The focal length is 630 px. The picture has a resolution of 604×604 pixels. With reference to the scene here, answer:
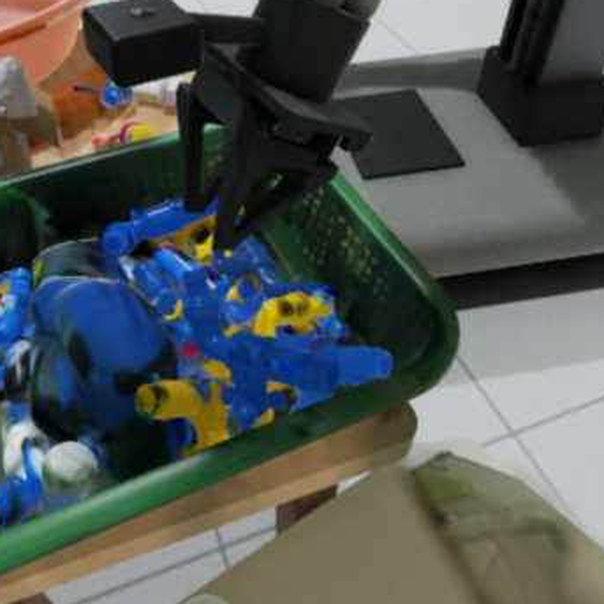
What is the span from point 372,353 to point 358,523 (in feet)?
0.95

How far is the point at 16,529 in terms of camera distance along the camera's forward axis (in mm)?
296

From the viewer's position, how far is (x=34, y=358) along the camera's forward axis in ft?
1.31

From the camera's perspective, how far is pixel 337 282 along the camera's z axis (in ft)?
1.58

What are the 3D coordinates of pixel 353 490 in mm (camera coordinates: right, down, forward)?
(44, 168, 610)

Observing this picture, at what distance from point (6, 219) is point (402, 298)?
30.4 cm

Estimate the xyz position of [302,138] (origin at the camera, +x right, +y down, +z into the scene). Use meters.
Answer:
(0.000, -0.077, 0.288)

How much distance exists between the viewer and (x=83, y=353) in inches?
14.01

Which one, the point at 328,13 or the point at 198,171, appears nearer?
the point at 328,13

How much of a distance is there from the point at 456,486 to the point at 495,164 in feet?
1.59

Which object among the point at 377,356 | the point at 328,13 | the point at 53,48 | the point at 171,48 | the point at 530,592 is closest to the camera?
the point at 171,48

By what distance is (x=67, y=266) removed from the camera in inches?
17.44

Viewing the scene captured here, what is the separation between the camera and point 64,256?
45.3cm

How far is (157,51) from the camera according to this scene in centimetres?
24.5

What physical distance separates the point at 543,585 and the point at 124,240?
1.426ft

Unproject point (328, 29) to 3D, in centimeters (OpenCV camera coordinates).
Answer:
(1.3, -12.9, 28.4)

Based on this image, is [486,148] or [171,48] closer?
[171,48]

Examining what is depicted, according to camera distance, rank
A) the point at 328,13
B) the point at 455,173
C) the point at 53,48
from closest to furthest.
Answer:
the point at 328,13
the point at 53,48
the point at 455,173

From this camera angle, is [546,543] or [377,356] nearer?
[377,356]

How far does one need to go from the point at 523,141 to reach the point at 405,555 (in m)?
0.61

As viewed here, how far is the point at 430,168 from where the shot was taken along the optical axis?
888 mm

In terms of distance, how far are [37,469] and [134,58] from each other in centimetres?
25.5

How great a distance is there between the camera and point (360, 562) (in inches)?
22.34
